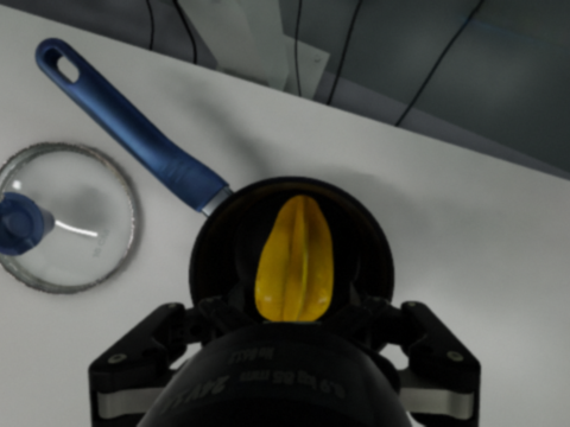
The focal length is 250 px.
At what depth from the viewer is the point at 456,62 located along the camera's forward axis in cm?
95.7

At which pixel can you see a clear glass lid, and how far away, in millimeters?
[51,190], 295 millimeters

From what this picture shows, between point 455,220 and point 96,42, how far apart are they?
45.7cm

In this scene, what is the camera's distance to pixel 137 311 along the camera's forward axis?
0.322 meters

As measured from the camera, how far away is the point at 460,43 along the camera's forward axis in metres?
0.951

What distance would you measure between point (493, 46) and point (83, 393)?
1.526 m

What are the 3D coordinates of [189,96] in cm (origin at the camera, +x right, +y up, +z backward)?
(-10.5, 13.3, -30.1)

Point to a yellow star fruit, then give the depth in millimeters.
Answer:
[284, 286], 243 millimeters

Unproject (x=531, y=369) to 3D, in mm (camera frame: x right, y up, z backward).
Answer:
(300, -189, -279)

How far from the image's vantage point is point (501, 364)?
282 millimetres

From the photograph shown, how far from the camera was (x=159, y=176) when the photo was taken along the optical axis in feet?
0.693

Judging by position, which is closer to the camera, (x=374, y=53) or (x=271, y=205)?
(x=271, y=205)

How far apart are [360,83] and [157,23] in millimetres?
848

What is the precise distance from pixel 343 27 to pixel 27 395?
4.233 ft

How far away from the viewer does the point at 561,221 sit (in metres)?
0.266

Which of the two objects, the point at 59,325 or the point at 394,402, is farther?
the point at 59,325

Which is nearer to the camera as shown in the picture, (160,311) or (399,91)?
(160,311)

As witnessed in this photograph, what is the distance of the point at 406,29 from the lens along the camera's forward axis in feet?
3.183

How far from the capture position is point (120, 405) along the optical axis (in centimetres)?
9.6
